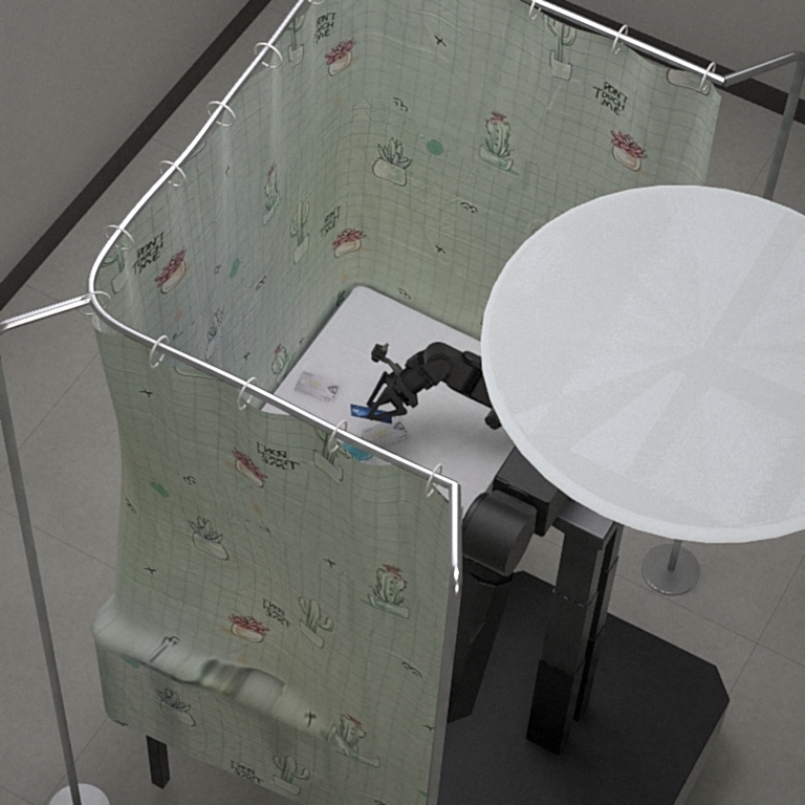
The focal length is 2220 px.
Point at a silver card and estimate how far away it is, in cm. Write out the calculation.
Pixel: (313, 384)
Edge pixels: (298, 380), (336, 392)
Span in pixels = √((336 - 298)² + (392 - 380)²) = 40 px
Actual span ≈ 8.5 cm
Depth = focal length · actual span / span in pixels = 2220 · 8.5 / 40 = 471.8 cm
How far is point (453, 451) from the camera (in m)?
4.605
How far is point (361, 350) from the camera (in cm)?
474.9
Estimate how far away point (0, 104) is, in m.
5.258
